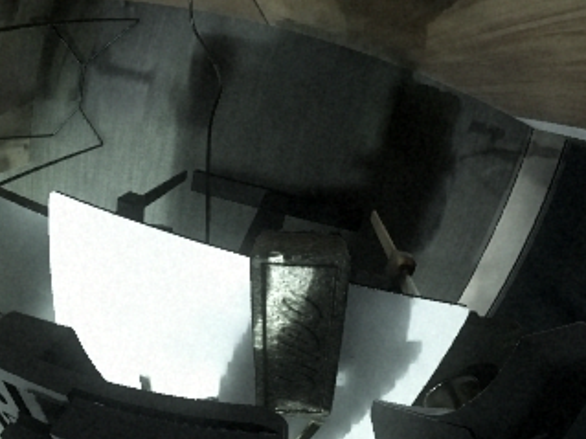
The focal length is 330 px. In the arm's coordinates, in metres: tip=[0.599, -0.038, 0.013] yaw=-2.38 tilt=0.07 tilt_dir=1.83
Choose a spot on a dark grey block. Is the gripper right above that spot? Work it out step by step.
Dark grey block: at (302, 379)
Where the gripper would land: (298, 352)
Gap right in the picture ≈ 0.002 m
Gap up in the picture ≈ -0.023 m
Picture right, in the arm's axes = (cos(yaw), sin(yaw)) = (cos(-2.38), sin(-2.38)) = (-0.724, -0.690)
Picture up, in the arm's axes = (-sin(yaw), cos(yaw)) = (0.690, -0.724)
Move = gap right * picture right + gap up * picture up = 0.002 * (-0.724, -0.690) + (-0.023) * (0.690, -0.724) = (-0.017, 0.015) m
Target = tip + move = (0.599, -0.038) + (-0.017, 0.015) = (0.582, -0.023) m
Distance to move = sqrt((-0.017)^2 + 0.015^2) = 0.023 m
Lined up (within 0.02 m)? 0.023 >= 0.02, so no
